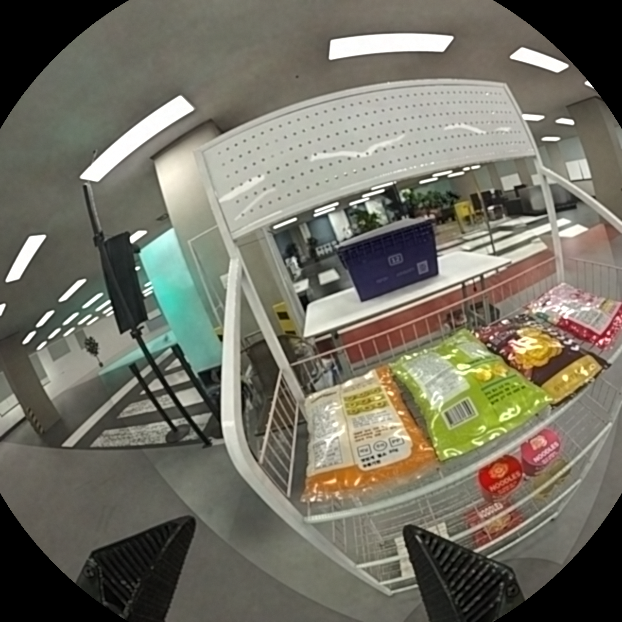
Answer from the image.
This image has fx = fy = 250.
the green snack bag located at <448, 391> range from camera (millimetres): 272
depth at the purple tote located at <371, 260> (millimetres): 1230
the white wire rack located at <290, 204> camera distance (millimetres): 365
